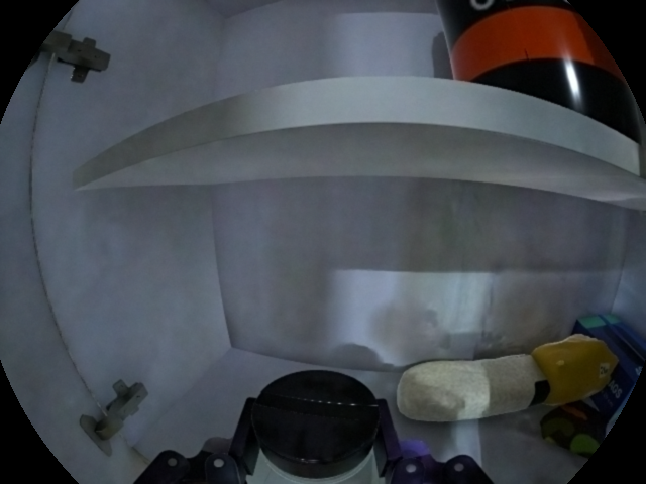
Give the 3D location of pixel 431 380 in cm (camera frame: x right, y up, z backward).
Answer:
(13.7, -17.6, -24.3)

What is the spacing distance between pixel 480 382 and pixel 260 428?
0.283 meters

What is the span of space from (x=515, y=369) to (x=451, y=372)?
0.101 meters

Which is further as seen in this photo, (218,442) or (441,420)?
(441,420)

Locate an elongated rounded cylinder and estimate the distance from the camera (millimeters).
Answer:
(423, 382), 244 millimeters

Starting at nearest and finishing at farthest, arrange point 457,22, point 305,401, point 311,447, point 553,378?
point 311,447 → point 305,401 → point 457,22 → point 553,378

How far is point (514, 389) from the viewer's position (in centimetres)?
18.7

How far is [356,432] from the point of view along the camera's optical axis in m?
0.072

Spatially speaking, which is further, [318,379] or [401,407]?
[401,407]

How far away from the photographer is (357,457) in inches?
2.60

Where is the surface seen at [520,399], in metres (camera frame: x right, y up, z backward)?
(0.251, -0.201, -0.177)

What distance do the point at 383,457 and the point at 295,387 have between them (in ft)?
0.176

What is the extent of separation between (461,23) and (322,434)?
281mm

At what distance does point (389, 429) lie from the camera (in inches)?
2.99

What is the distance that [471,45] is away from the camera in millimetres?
110

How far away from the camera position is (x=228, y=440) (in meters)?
0.070

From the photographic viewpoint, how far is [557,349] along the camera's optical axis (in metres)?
0.190

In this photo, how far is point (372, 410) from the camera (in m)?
0.084
